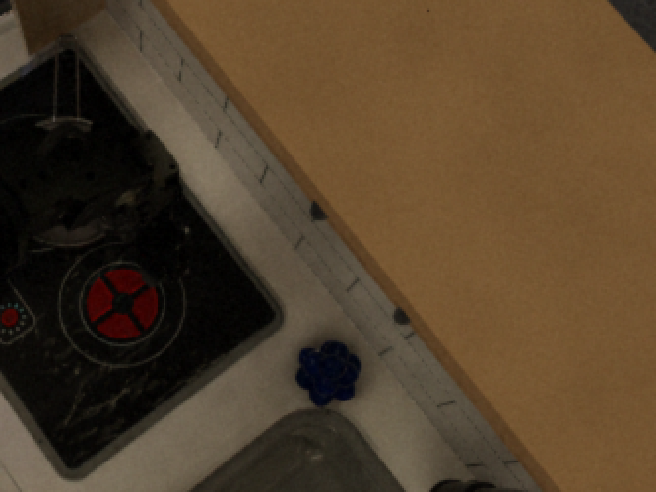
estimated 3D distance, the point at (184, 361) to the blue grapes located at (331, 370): 4.2 inches
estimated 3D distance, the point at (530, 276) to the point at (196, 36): 4.7 inches
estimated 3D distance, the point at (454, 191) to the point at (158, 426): 17.3 inches
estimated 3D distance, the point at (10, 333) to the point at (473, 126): 18.4 inches
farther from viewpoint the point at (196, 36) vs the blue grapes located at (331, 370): the blue grapes located at (331, 370)
